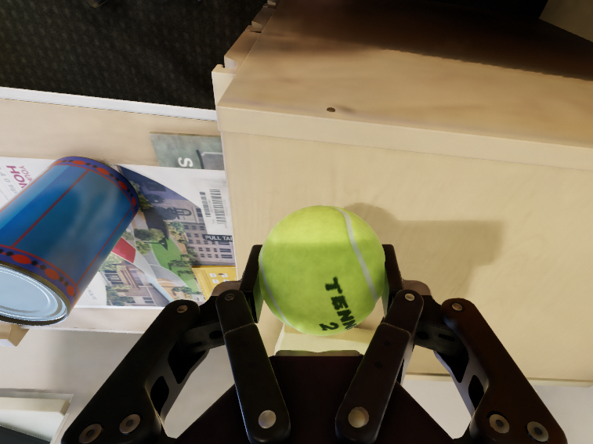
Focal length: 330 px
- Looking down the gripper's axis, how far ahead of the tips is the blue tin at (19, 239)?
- 1.8 centimeters.
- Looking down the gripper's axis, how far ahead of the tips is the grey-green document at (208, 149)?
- 10.9 centimeters.
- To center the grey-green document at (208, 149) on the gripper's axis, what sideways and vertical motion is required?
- Left by 9.6 centimeters and up by 2.3 centimeters.
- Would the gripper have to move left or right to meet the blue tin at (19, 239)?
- Left.
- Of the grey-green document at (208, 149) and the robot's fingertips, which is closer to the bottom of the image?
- The robot's fingertips.
